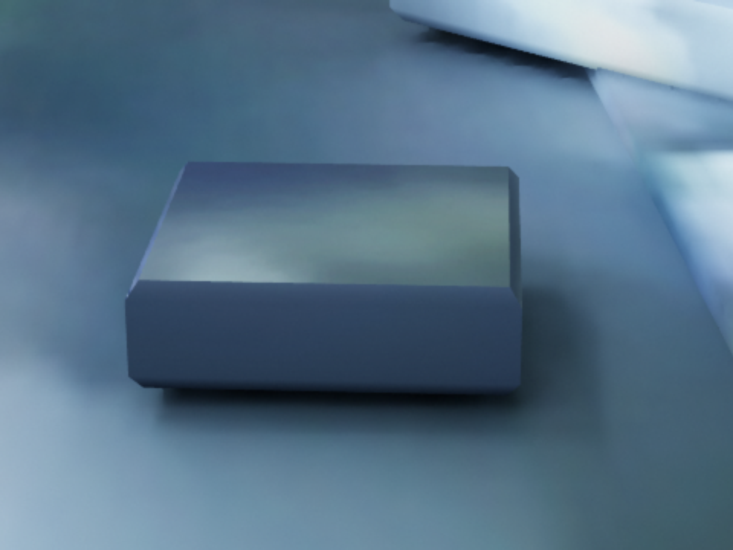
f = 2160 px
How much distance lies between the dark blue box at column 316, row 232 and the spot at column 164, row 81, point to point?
Just about 24.1 centimetres.
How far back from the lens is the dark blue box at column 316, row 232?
Estimated at 51.1 centimetres.
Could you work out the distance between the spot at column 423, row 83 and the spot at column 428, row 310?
Around 26.7 centimetres, point to point.
